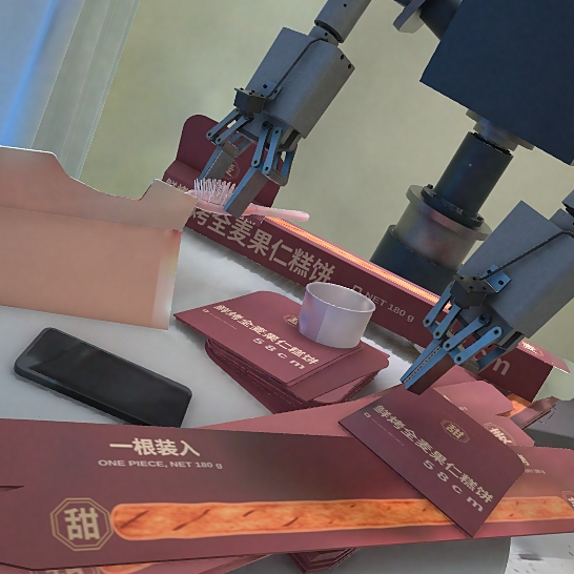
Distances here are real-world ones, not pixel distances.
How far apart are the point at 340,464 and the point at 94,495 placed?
0.736 ft

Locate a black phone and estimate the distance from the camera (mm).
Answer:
(132, 401), 544 mm

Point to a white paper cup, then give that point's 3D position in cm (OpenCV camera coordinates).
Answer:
[344, 326], at (6.6, 4.5, 73.1)

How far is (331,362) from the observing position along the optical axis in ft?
2.327

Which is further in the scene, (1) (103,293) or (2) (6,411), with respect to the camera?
(1) (103,293)

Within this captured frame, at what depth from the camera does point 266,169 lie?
67.9 cm

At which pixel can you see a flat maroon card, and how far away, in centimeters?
(466, 475), 62.3 centimeters

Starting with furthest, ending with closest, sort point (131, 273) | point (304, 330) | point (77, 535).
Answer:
point (304, 330) > point (131, 273) > point (77, 535)

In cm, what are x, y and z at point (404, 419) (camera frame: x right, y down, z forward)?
(12.2, 13.9, 66.3)

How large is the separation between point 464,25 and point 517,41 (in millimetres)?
87

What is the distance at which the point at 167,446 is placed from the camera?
1.560 ft

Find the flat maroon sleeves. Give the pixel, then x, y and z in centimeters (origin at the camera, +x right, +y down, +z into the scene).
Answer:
[294,357], at (0.8, 7.6, 68.5)

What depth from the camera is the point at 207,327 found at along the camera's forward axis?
687mm

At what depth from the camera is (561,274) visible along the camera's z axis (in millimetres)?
563

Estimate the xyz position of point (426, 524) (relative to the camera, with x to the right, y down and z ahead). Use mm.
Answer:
(118, 200, 536)

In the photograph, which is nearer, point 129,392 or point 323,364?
point 129,392

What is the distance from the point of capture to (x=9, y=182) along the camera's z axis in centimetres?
57.5

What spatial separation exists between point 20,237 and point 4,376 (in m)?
0.145

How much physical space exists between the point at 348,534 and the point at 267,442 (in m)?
0.100

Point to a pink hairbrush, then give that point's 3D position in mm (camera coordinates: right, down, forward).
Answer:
[207, 203], at (-87, -92, 701)

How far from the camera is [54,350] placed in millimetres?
554

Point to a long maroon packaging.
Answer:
[158, 496]

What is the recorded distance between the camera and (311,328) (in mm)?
738
